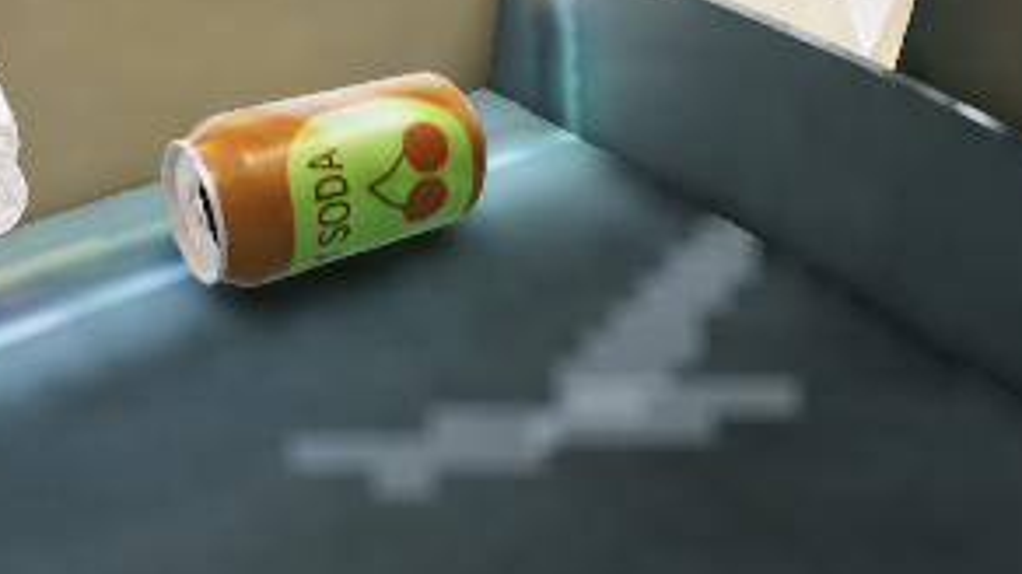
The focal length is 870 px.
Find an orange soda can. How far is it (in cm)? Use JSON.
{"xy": [309, 208], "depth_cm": 30.1}
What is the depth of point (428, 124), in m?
0.33
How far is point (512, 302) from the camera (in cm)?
34.0
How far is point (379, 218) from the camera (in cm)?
32.4
